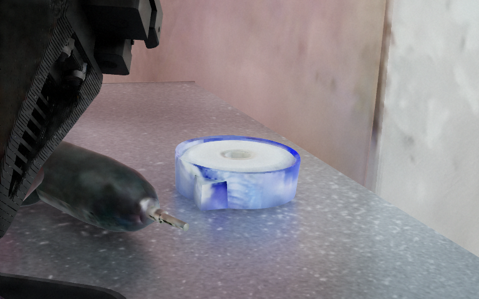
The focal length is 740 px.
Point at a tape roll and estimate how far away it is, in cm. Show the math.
Location: (239, 161)
Endpoints: (175, 173), (299, 170)
Apparent size = sqrt((299 - 175)**2 + (173 - 170)**2) = 124 px
Real size ~ 8.9 cm
Distance = focal length * real size / apparent size = 740 * 8.9 / 124 = 53.1 cm
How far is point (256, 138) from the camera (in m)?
0.59
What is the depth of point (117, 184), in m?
0.44
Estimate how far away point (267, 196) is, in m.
0.52
